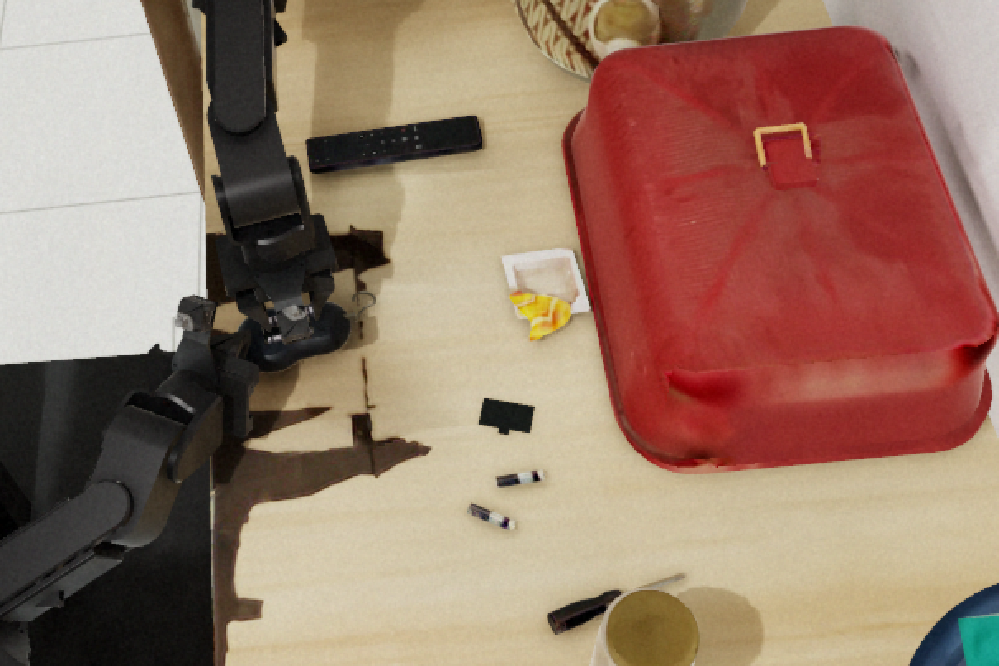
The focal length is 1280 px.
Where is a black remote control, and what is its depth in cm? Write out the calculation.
Pixel: (327, 159)
Opposite edges: (307, 156), (480, 132)
Apparent size = √((480 − 307)² + (156 − 132)²) = 175 px
Physical size ≈ 18.7 cm
Distance from the camera = focal length × physical size / apparent size = 1280 × 18.7 / 175 = 136.8 cm
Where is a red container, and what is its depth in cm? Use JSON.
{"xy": [733, 237], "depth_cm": 110.7}
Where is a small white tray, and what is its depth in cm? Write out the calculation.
Pixel: (540, 294)
Opposite edges: (510, 300), (581, 278)
Apparent size = √((581 − 510)² + (300 − 278)²) = 74 px
Physical size ≈ 7.4 cm
Distance from the camera = focal length × physical size / apparent size = 1280 × 7.4 / 74 = 128.0 cm
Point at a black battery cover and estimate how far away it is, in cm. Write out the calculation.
Pixel: (501, 420)
Opposite edges: (480, 413), (531, 422)
Apparent size = √((531 − 480)² + (422 − 413)²) = 52 px
Physical size ≈ 4.8 cm
Distance from the camera = focal length × physical size / apparent size = 1280 × 4.8 / 52 = 118.2 cm
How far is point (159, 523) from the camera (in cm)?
108.8
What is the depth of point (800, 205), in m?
1.122
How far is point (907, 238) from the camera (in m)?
1.095
